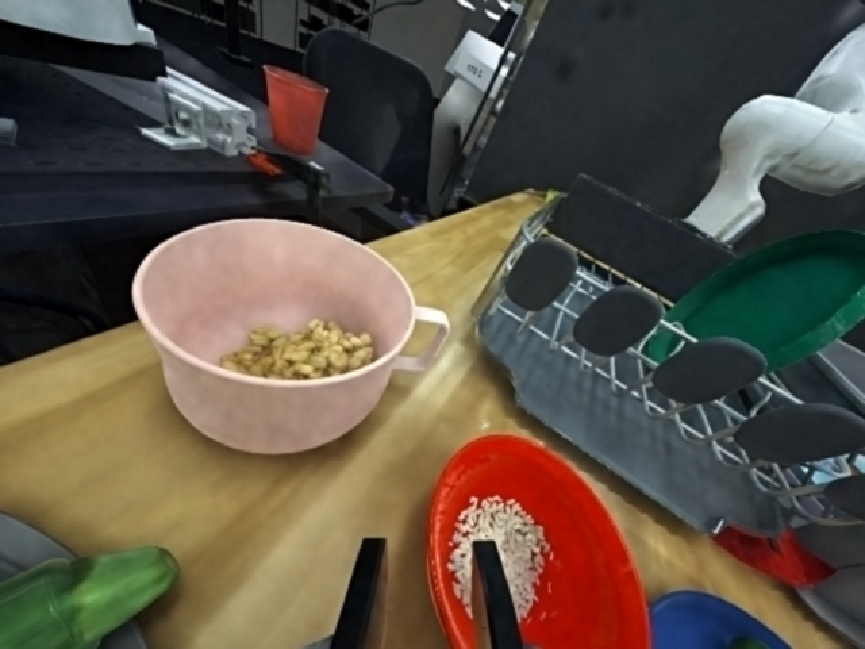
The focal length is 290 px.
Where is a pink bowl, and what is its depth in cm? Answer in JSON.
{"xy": [210, 284], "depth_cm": 17.4}
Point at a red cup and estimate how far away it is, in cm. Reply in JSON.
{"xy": [293, 103], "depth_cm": 38.2}
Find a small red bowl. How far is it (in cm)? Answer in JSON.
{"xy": [572, 615], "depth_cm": 14.9}
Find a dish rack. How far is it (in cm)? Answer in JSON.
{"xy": [537, 333], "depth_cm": 27.6}
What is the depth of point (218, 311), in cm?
19.3
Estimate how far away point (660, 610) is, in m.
0.18
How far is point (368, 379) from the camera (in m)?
0.14
